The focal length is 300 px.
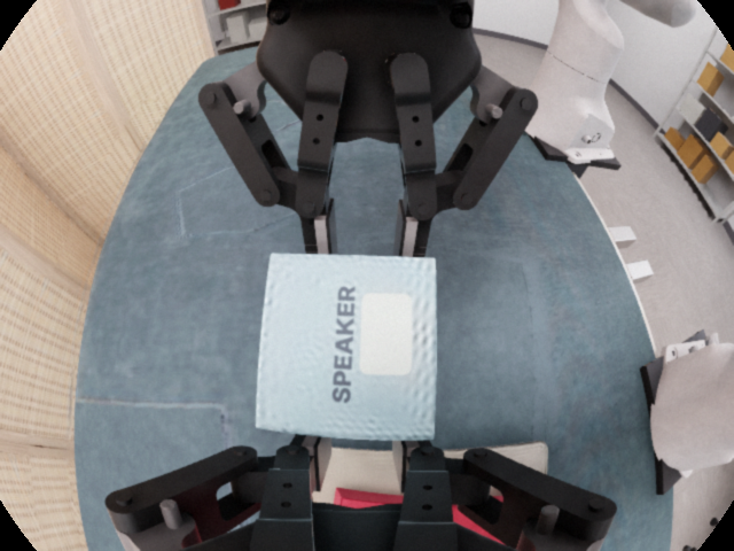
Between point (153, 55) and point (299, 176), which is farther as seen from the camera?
point (153, 55)

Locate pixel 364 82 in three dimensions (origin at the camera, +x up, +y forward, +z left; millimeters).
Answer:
(68, 89, 1)

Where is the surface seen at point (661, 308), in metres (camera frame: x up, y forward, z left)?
(-0.181, 1.057, -1.631)

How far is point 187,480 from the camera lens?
6.1 cm

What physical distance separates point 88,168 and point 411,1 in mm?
1239

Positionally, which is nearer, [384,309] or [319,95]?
[319,95]

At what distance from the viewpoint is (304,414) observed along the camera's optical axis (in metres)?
0.099

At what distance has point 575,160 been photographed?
0.372m

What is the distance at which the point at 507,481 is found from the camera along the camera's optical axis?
6.6cm

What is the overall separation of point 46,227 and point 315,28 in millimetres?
1130

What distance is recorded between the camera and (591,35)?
0.219 metres

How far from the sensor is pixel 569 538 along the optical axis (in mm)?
40

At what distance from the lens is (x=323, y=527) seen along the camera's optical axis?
2.07 inches

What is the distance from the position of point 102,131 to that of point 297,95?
1083mm

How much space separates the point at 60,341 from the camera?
52.0cm

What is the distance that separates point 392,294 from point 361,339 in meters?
0.021

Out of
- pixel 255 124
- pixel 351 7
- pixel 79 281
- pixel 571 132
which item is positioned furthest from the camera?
pixel 79 281
